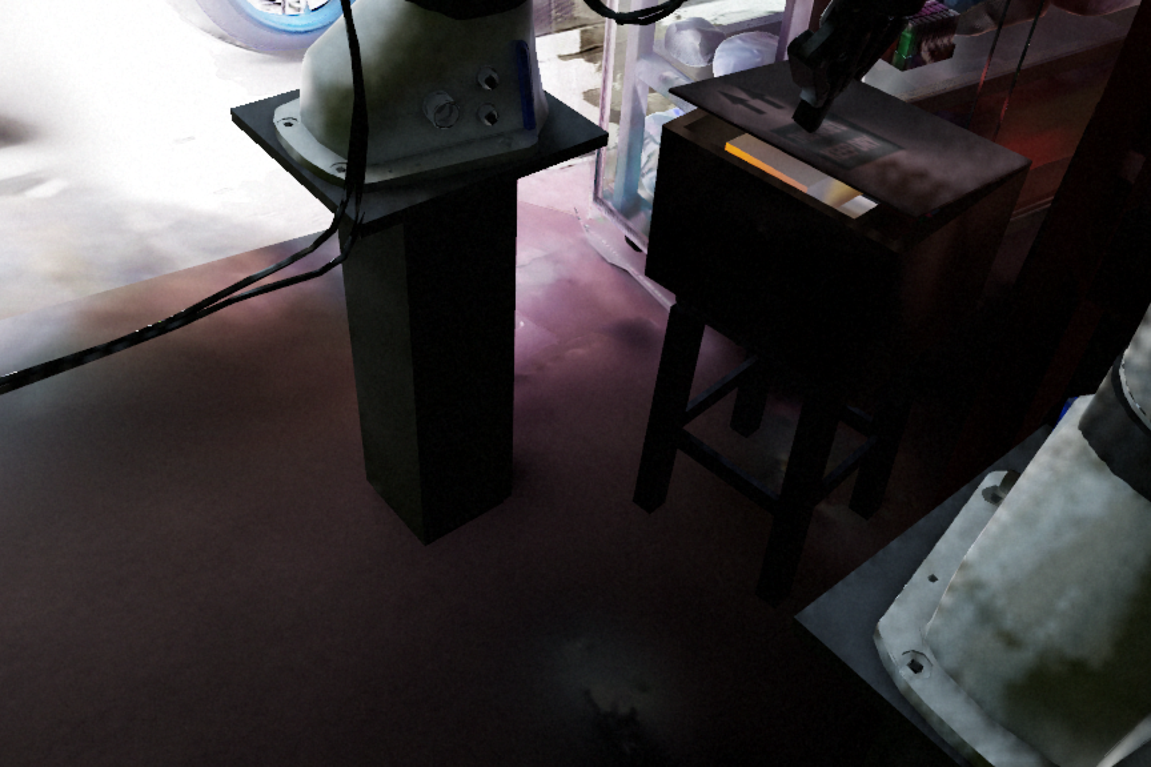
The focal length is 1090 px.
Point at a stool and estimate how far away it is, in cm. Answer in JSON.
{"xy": [822, 408], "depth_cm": 95.1}
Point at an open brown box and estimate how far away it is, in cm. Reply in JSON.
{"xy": [863, 308], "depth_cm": 85.3}
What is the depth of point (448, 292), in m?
0.944
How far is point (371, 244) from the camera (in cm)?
92.9
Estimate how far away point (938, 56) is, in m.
1.374
